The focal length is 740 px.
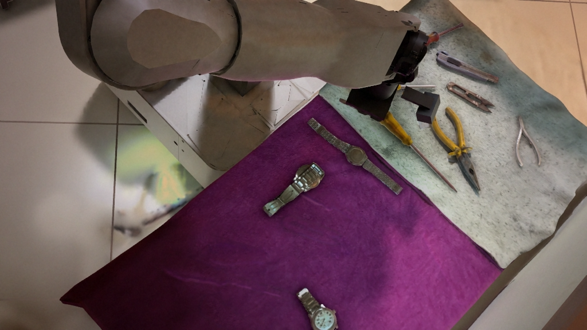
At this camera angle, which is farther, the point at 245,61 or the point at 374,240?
the point at 374,240

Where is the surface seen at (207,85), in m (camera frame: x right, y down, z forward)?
(-0.215, -0.199, 1.848)

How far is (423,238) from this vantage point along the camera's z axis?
49.25 inches

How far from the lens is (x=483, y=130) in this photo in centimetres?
133.6

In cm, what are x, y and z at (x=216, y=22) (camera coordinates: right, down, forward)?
(-8.0, -14.9, 76.5)

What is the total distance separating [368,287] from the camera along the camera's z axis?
3.961 ft

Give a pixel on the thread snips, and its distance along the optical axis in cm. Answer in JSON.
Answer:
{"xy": [471, 93], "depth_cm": 135.2}

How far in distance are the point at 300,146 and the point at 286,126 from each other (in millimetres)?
43

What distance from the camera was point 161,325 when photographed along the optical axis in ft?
3.731

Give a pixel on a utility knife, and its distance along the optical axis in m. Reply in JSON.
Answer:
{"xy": [447, 58], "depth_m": 1.361}

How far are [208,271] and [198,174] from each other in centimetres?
75.0

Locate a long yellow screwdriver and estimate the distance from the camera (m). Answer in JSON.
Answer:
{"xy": [398, 130], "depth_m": 1.287}

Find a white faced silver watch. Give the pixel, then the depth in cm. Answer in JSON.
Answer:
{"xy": [322, 320], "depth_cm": 116.3}

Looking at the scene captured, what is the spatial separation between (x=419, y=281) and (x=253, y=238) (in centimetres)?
28.7

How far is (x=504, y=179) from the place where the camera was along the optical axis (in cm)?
130.9

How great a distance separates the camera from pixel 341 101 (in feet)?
4.080

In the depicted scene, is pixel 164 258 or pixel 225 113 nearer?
pixel 164 258

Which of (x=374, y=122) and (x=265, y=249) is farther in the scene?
(x=374, y=122)

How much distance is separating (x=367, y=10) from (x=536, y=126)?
0.543m

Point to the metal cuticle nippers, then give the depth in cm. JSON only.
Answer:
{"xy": [534, 146], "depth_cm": 133.2}

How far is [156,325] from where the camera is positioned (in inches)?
44.73

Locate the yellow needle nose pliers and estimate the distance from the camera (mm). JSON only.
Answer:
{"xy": [465, 158], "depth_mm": 1296}

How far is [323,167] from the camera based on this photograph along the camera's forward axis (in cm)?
126.9
